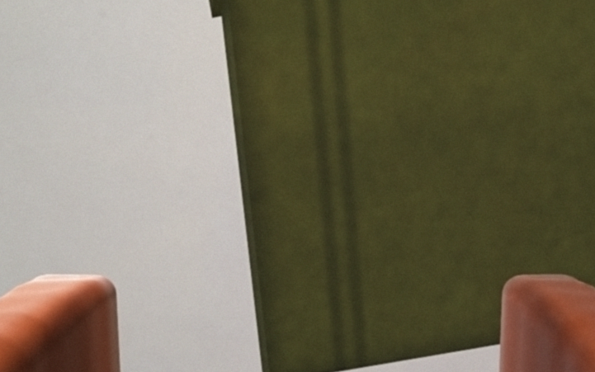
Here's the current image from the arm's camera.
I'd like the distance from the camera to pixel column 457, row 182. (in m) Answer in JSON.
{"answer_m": 0.188}

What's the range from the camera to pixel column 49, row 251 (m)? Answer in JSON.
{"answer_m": 0.505}

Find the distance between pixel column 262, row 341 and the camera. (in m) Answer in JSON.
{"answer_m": 0.194}

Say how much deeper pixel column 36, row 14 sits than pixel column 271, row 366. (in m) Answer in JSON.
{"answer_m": 0.356}

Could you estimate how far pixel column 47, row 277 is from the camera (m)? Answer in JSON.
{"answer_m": 0.103}

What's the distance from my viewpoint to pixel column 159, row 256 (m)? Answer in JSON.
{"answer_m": 0.528}

